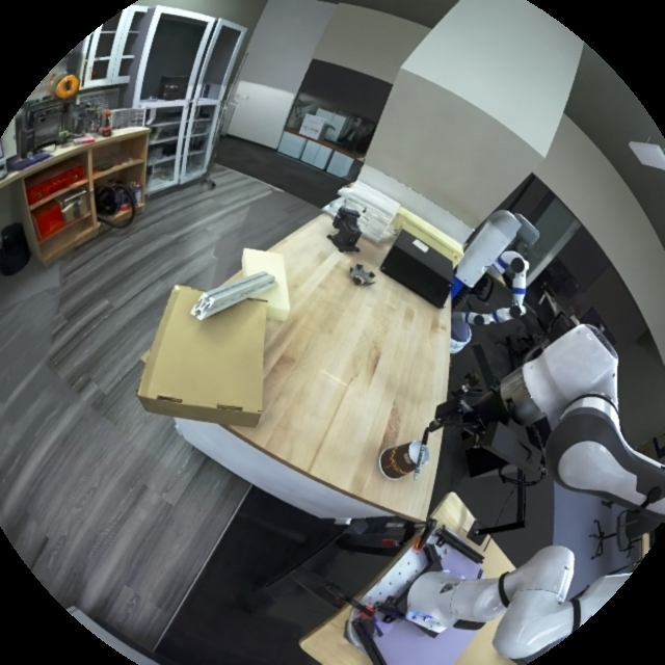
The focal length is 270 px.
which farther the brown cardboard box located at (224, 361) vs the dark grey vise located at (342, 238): The dark grey vise.
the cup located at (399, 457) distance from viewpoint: 541 mm.
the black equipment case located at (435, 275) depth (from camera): 1057 mm.
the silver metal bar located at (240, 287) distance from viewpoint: 604 mm.
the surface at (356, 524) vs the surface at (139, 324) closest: The surface at (356, 524).
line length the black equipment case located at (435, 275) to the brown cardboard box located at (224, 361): 908 mm.
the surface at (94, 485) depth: 774 mm.
